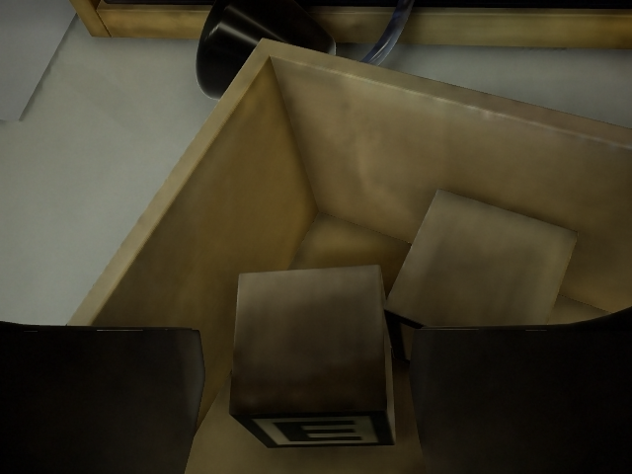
The gripper's remaining advance to be level with pixel 513,55 is 10.7 centimeters.
Pixel 619,185 lies ahead of the gripper tips, along the gripper axis, by 1.1 centimeters.
Laterally, pixel 431,225 lies away from the gripper tips by 2.5 centimeters right.
